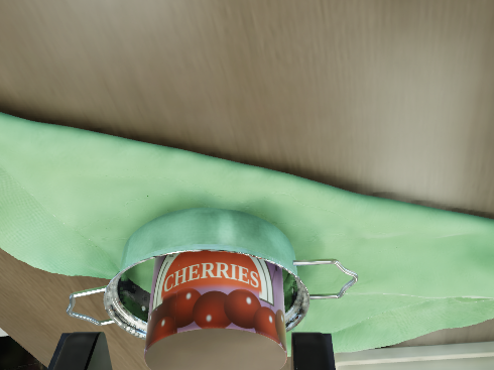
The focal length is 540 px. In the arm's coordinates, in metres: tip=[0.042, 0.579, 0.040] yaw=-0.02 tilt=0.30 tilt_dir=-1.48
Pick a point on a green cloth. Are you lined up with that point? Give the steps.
Green cloth: at (67, 211)
Where the gripper would land: (214, 23)
Error right in the picture ≈ -0.071 m
Error up in the picture ≈ -0.087 m
Picture right, in the arm's axes = (cos(yaw), sin(yaw)) = (cos(-0.02), sin(-0.02)) = (1.000, -0.020)
Picture up, in the arm's axes = (-sin(yaw), cos(yaw)) = (0.020, 1.000)
Move = error right * picture right + error up * picture up = -0.071 * (1.000, -0.020) + (-0.087) * (0.020, 1.000) = (-0.073, -0.086) m
Goal = tip + move = (0.042, 0.579) + (-0.073, -0.086) = (-0.031, 0.493) m
Length of the move = sqrt((-0.073)^2 + (-0.086)^2) = 0.113 m
Lined up (within 0.02 m)? 0.113 >= 0.02, so no
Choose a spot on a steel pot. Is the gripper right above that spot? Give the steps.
Steel pot: at (172, 228)
Where the gripper would land: (214, 23)
Error right in the picture ≈ -0.024 m
Error up in the picture ≈ -0.094 m
Picture right, in the arm's axes = (cos(yaw), sin(yaw)) = (cos(-0.02), sin(-0.02)) = (1.000, -0.020)
Picture up, in the arm's axes = (-sin(yaw), cos(yaw)) = (0.020, 1.000)
Move = error right * picture right + error up * picture up = -0.024 * (1.000, -0.020) + (-0.094) * (0.020, 1.000) = (-0.026, -0.094) m
Goal = tip + move = (0.042, 0.579) + (-0.026, -0.094) = (0.016, 0.485) m
Length of the move = sqrt((-0.026)^2 + (-0.094)^2) = 0.098 m
Lined up (within 0.02 m)? 0.098 >= 0.02, so no
